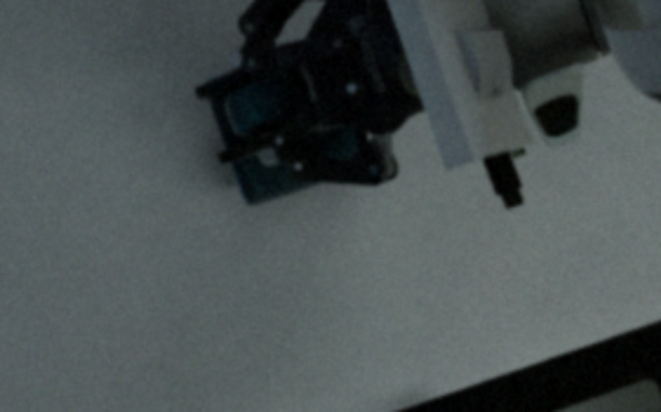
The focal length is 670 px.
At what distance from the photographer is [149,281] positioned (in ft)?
1.692

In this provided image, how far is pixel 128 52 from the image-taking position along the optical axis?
52.1 centimetres

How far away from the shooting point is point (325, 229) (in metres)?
0.540

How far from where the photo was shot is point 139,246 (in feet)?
1.692

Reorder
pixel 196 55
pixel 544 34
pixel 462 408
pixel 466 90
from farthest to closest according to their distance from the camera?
pixel 462 408
pixel 196 55
pixel 544 34
pixel 466 90

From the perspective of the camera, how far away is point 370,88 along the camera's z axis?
0.374 meters

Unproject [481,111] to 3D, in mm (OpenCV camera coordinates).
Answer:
(61, -38, 267)

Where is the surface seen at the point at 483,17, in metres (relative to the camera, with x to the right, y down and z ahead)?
(0.067, -0.082, 0.286)

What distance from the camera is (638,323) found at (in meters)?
0.584

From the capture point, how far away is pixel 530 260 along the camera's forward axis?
569mm

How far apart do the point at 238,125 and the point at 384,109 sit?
0.310 ft

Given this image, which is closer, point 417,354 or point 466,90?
point 466,90

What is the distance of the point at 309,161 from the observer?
1.289ft

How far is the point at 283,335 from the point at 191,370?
7.3 centimetres

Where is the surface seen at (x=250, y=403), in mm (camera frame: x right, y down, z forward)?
(-61, 152, 524)

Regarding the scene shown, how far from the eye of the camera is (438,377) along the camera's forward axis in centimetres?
55.0

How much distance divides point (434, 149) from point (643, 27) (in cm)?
33.3

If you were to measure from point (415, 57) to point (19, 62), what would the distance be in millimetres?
352

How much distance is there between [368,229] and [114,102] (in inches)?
8.55

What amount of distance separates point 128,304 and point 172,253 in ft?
0.162

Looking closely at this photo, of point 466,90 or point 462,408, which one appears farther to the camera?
point 462,408

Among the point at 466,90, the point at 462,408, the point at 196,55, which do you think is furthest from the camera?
the point at 462,408

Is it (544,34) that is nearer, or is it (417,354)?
(544,34)
